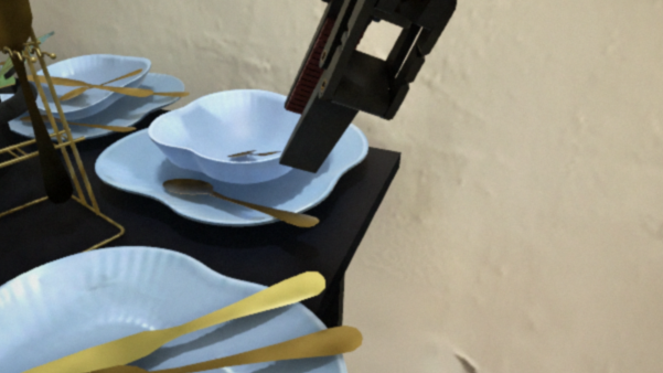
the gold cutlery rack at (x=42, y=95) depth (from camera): 37.3 centimeters
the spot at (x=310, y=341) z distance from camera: 27.4 centimeters
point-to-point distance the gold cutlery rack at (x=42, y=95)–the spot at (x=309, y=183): 24.4 centimeters
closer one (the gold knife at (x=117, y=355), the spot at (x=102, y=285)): the gold knife at (x=117, y=355)
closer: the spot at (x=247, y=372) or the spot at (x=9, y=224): the spot at (x=247, y=372)
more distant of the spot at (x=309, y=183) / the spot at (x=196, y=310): the spot at (x=309, y=183)
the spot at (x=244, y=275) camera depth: 36.1 centimeters
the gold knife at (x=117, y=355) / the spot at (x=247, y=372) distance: 7.8 centimeters
